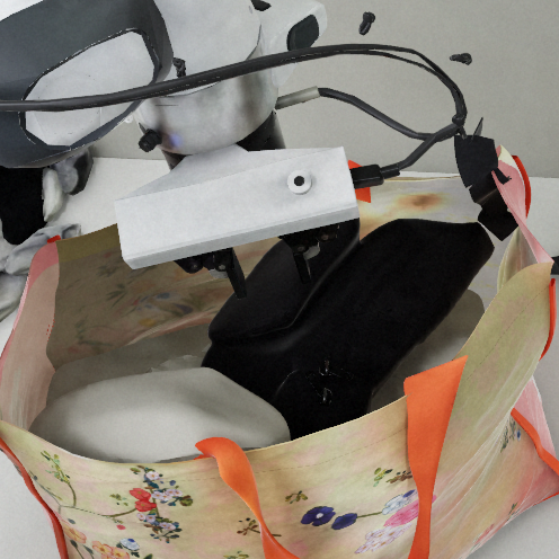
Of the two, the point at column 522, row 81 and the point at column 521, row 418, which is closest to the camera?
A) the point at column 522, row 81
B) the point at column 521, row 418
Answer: B)
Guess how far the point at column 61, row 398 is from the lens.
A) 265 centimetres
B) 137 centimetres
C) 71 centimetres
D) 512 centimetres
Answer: C)
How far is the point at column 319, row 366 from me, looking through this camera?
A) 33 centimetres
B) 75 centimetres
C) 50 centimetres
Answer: B)
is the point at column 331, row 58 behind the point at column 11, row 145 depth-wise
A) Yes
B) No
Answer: A)
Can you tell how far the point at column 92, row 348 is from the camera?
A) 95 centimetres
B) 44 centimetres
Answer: A)
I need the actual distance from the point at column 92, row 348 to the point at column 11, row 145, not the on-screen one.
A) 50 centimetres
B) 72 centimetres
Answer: A)
